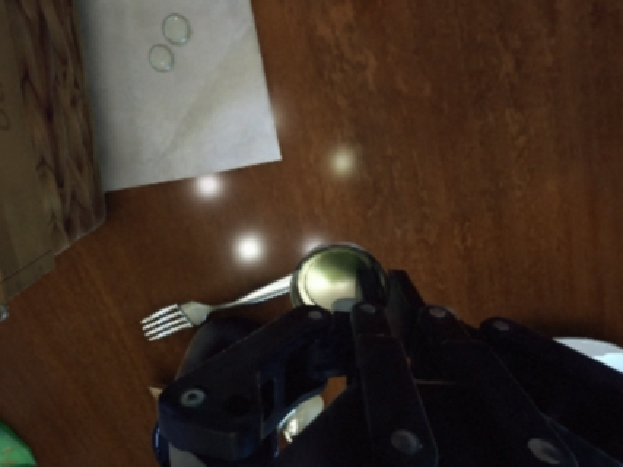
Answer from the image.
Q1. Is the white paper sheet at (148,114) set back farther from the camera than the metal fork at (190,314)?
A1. no

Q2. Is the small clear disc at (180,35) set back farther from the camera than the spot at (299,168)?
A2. no

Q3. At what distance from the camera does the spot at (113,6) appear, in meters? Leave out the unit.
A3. 0.240

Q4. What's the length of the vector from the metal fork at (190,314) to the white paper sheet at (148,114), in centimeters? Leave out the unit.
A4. 16.2

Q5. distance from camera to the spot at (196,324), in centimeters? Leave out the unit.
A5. 31.7

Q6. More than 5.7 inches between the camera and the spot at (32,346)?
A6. yes

